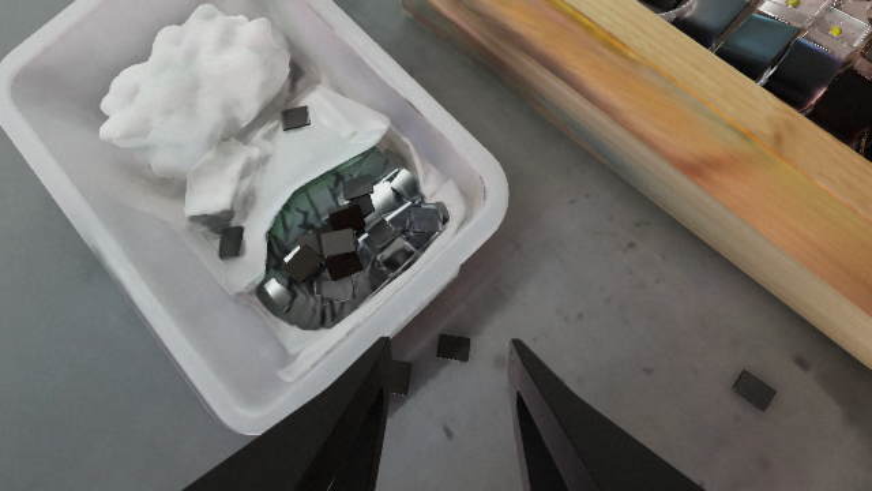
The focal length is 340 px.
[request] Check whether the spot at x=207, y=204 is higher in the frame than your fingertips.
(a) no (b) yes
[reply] b
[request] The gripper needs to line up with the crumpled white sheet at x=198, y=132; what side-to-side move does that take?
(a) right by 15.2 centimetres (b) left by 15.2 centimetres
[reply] b
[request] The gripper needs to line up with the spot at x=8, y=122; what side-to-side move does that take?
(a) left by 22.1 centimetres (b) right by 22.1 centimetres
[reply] a
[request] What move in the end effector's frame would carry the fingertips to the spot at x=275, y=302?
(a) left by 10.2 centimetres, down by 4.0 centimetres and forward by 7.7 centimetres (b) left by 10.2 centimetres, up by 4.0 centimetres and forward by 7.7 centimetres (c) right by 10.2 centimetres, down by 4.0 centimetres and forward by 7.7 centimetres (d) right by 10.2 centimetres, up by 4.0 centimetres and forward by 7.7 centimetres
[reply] a
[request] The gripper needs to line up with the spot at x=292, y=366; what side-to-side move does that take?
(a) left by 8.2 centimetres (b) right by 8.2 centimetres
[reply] a
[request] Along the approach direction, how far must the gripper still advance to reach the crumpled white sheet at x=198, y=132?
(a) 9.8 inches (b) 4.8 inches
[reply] b
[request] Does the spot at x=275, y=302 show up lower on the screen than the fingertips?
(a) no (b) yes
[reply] a
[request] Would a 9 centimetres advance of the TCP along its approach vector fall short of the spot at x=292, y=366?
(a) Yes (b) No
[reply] b
